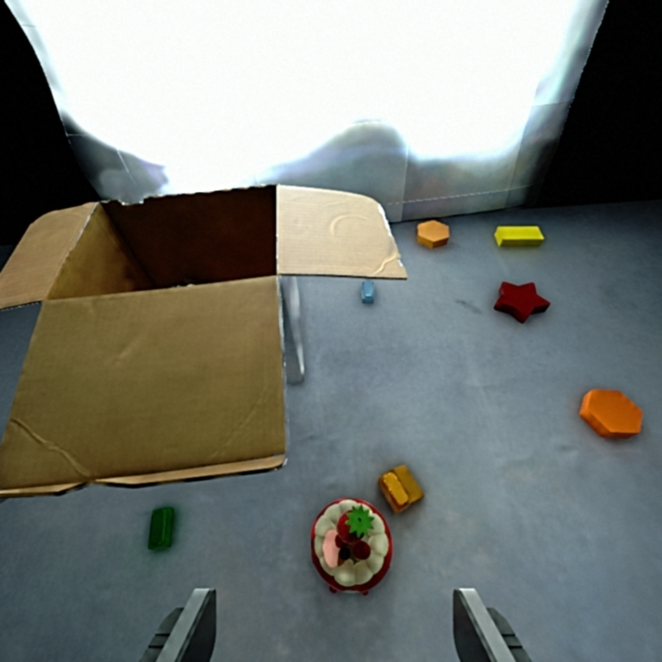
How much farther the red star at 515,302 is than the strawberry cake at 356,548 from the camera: 7.1 inches.
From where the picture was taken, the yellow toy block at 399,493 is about 11.9 inches away.
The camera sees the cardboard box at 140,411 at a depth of 8.7 inches.
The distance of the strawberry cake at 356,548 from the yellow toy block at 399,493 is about 2.6 inches.
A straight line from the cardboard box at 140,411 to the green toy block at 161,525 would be 5.8 inches long.
